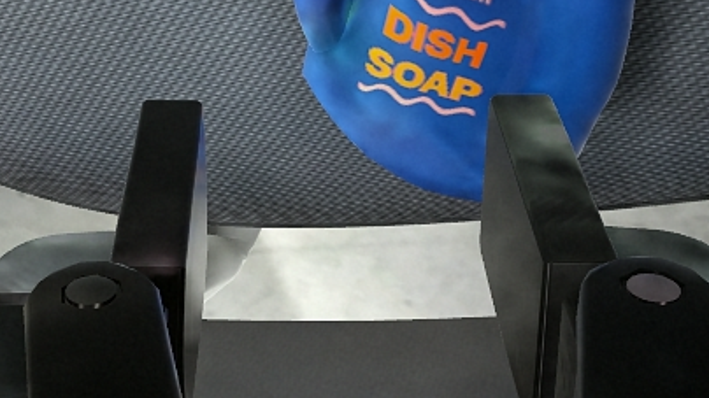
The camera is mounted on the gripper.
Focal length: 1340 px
**Question:** Measured only along the gripper's pointing direction, how far away from the fingertips is the point at [525, 4] in centimetres? Digits only.
**Answer:** 9.8

**Question:** Is the point at [525, 4] on the gripper's right or left side?
**Answer:** right

